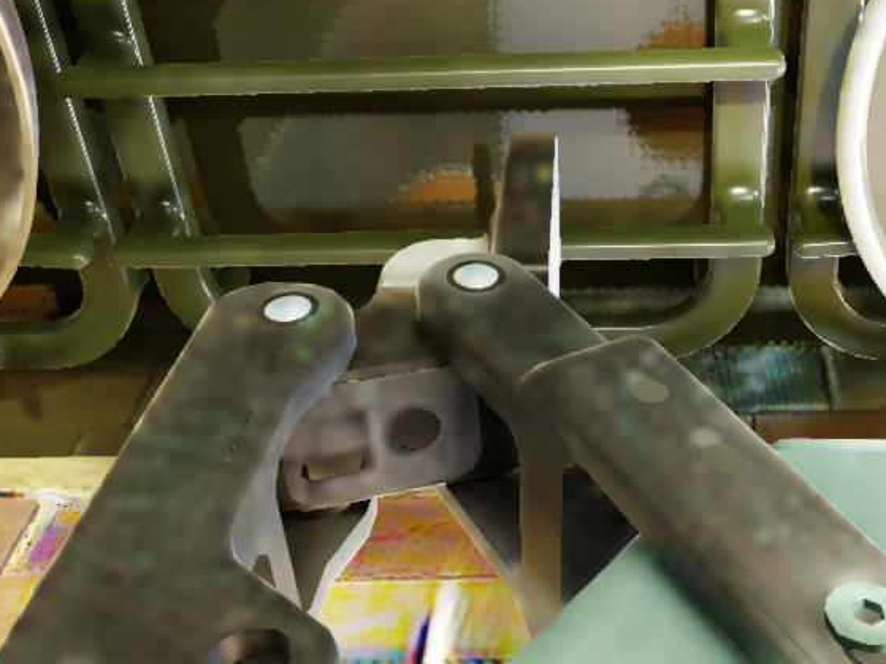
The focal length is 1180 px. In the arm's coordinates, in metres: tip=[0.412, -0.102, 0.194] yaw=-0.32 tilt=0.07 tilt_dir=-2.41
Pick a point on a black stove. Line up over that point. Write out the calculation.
Black stove: at (190, 295)
Spot straight below the gripper: above the picture
Offset right in the picture ≈ -0.166 m
Offset up in the picture ≈ -0.141 m
Picture right, in the arm's axes = (cos(yaw), sin(yaw)) = (cos(-0.32), sin(-0.32)) = (0.949, -0.315)
Picture up, in the arm's axes = (-sin(yaw), cos(yaw)) = (0.315, 0.949)
Move = offset right × picture right + offset up × picture up = -0.166 × (0.949, -0.315) + (-0.141) × (0.315, 0.949) = (-0.202, -0.082) m
Goal = tip + move = (0.412, -0.102) + (-0.202, -0.082) = (0.210, -0.184) m
Length of the move = √((-0.202)² + (-0.082)²) = 0.218 m
Lined up to begin with (within 0.02 m)? 0.218 ≥ 0.02, so no
